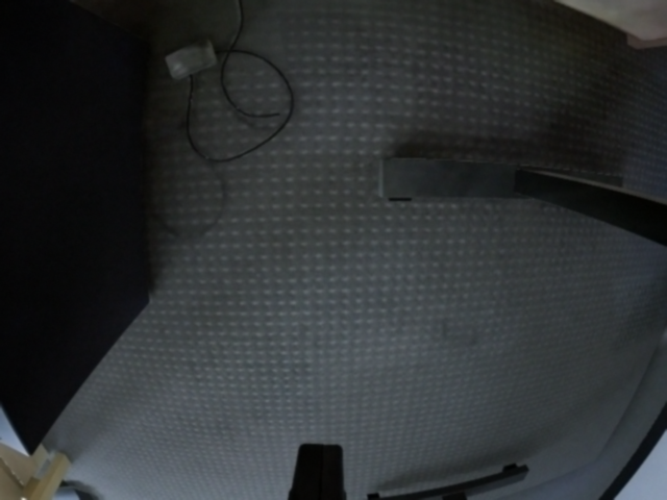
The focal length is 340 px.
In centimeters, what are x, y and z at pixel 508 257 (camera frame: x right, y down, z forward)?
(39.6, 1.8, 70.4)

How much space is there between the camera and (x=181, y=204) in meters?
0.617

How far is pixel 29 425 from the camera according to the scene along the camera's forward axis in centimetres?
25.2

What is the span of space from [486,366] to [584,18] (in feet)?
3.054

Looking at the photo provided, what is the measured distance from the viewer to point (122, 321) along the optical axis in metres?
0.530

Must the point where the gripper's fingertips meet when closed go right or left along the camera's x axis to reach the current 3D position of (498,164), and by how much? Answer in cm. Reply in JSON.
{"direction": "right", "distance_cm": 30.5}

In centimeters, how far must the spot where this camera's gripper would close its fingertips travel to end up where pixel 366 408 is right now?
81.1

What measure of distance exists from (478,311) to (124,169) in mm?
797

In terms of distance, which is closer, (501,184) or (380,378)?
(501,184)

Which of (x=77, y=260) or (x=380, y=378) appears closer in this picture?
(x=77, y=260)

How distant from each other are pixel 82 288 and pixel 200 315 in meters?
0.313

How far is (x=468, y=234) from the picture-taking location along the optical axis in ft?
2.229

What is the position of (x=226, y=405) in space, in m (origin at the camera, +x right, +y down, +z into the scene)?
(-0.273, 0.399, 0.781)

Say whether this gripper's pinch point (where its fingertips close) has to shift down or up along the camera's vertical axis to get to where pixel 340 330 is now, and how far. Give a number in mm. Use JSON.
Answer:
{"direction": "down", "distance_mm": 112}

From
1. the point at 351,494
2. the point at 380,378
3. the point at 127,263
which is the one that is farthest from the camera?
the point at 351,494

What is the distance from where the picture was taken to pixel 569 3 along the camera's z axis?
0.462m

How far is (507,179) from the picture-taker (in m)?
0.568

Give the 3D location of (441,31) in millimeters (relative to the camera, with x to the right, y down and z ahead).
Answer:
(209, -423, 544)

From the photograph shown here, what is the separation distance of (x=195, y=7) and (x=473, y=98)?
571mm

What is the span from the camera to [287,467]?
0.875 meters

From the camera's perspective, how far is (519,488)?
3.521 ft

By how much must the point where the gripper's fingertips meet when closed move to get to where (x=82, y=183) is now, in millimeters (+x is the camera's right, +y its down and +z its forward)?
(-352, -157, 303)

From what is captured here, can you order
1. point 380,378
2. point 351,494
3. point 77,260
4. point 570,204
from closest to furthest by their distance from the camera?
point 77,260
point 570,204
point 380,378
point 351,494

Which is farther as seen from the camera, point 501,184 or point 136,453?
point 136,453

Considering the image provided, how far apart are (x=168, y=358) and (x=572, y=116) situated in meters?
1.113

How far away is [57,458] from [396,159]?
151.7cm

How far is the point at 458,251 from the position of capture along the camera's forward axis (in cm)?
69.0
